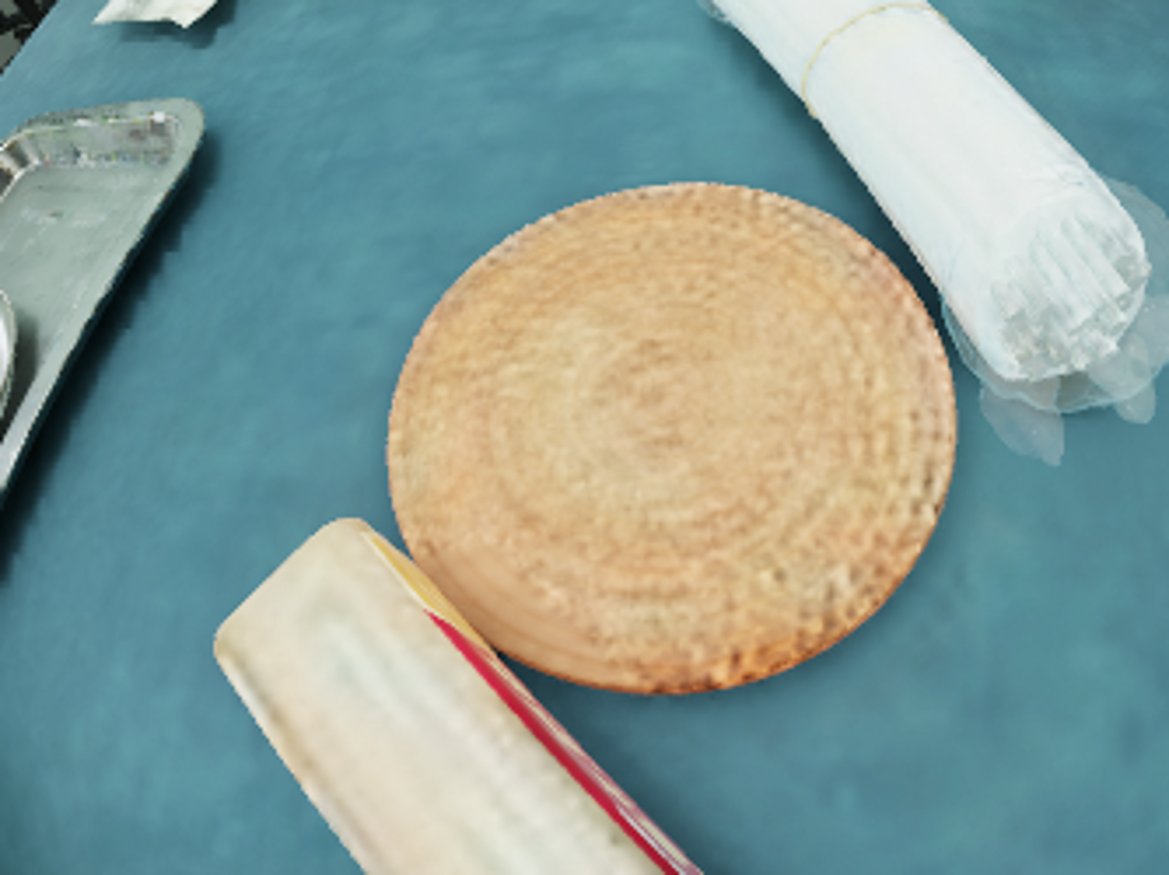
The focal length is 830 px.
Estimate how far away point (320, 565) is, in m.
0.17
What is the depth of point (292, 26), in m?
0.34
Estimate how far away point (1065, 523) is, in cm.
18.7
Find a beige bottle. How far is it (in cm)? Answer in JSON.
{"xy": [477, 820], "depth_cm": 14.2}
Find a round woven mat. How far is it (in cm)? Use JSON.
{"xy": [715, 449], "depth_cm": 20.5}
